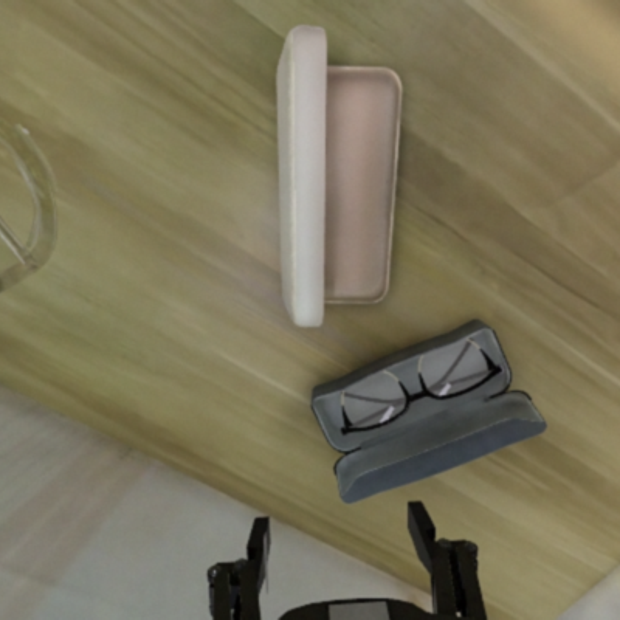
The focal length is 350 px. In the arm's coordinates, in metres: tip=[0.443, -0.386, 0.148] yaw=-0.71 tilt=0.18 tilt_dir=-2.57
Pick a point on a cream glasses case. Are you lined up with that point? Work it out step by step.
Cream glasses case: pixel (321, 146)
Going straight down, the gripper lands at: (335, 384)
Error right in the picture ≈ -0.003 m
Error up in the picture ≈ 0.185 m
Picture right, in the arm's axes = (cos(yaw), sin(yaw)) = (cos(-0.71), sin(-0.71)) = (0.758, -0.652)
Picture up, in the arm's axes = (-sin(yaw), cos(yaw)) = (0.652, 0.758)
Move = error right × picture right + error up × picture up = -0.003 × (0.758, -0.652) + 0.185 × (0.652, 0.758) = (0.118, 0.142) m
Target = tip + move = (0.443, -0.386) + (0.118, 0.142) = (0.561, -0.244) m
Distance to move = √(0.118² + 0.142²) = 0.185 m
Lined up (within 0.02 m)? 0.185 ≥ 0.02, so no
